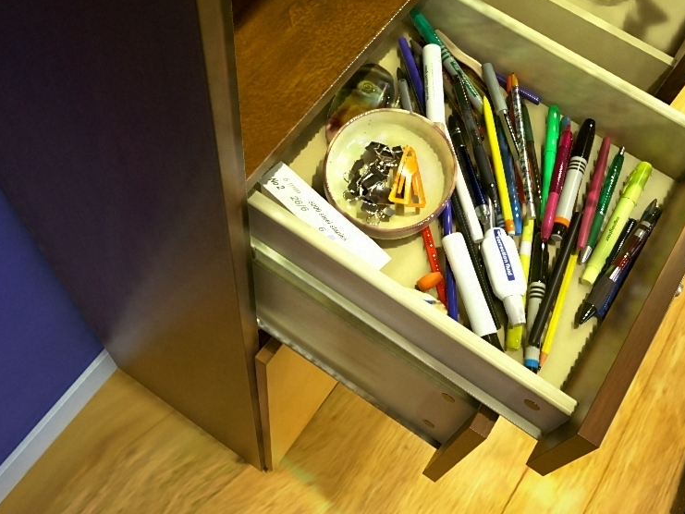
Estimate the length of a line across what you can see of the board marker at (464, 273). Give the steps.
Physical span ≈ 8.8 cm
Edge pixels: (450, 234), (486, 334)
Span in the image = sqrt((486 - 450)^2 + (334 - 234)^2) = 106 px
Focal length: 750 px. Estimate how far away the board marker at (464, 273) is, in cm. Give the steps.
Depth = focal length * physical span / span in the image = 750 * 8.8 / 106 = 62.3 cm
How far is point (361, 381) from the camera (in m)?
0.758
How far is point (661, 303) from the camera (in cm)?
53.7
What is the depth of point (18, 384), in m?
1.253
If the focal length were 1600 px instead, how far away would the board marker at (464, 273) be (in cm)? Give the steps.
Depth = focal length * physical span / span in the image = 1600 * 8.8 / 106 = 132.8 cm
